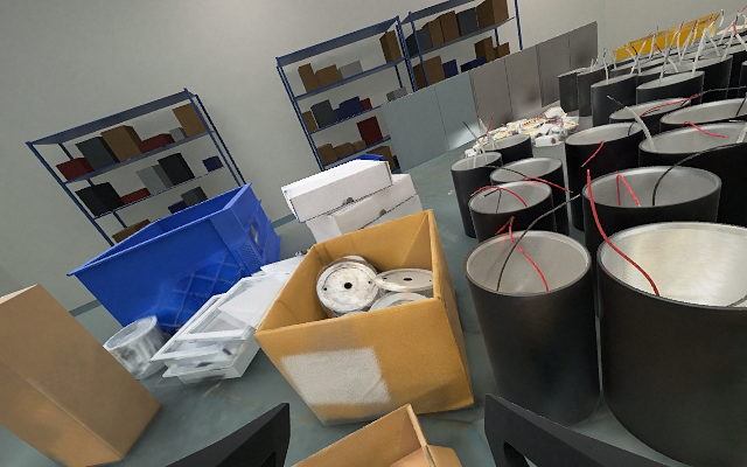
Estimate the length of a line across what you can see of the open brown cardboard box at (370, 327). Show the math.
Real size ~ 21.4 cm
Endpoints: (266, 354), (457, 306)
Apparent size = sqrt((457 - 266)**2 + (354 - 306)**2) = 197 px
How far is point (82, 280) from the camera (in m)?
0.594
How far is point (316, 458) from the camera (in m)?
0.249
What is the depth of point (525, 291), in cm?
30.3
